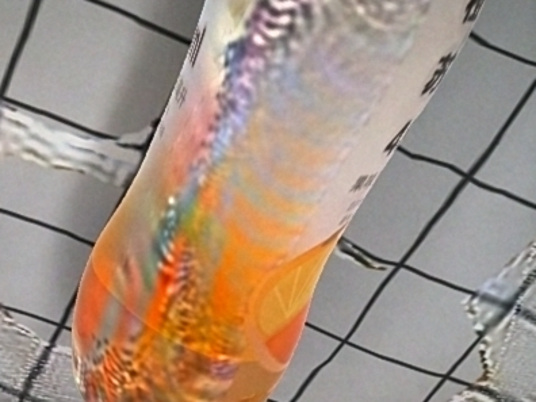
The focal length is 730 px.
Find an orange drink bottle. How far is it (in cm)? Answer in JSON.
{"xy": [283, 79], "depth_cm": 14.9}
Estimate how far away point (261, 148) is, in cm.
15.9
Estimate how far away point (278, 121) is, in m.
0.155
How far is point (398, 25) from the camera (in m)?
0.142
